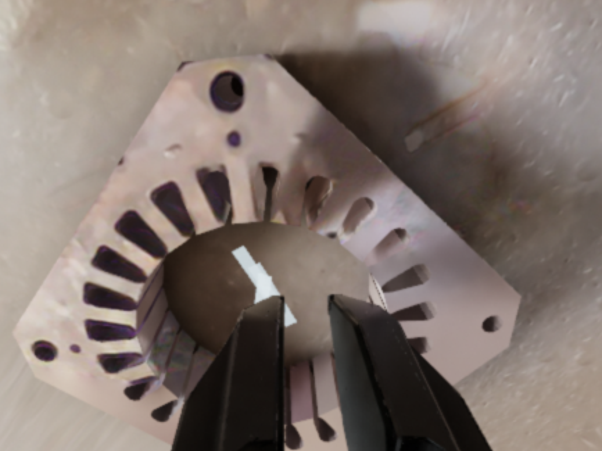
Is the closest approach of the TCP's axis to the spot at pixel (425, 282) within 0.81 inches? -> no
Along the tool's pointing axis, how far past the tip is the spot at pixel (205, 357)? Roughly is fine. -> 4 centimetres along the approach axis.
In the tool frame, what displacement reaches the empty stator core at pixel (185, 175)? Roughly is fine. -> It's 3 centimetres to the left, 3 centimetres up and 2 centimetres forward in the gripper's frame.
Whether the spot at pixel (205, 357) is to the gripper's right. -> no
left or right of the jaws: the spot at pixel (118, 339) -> I'd say left.
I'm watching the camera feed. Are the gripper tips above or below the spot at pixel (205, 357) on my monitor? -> In the image, the gripper tips are above the spot at pixel (205, 357).
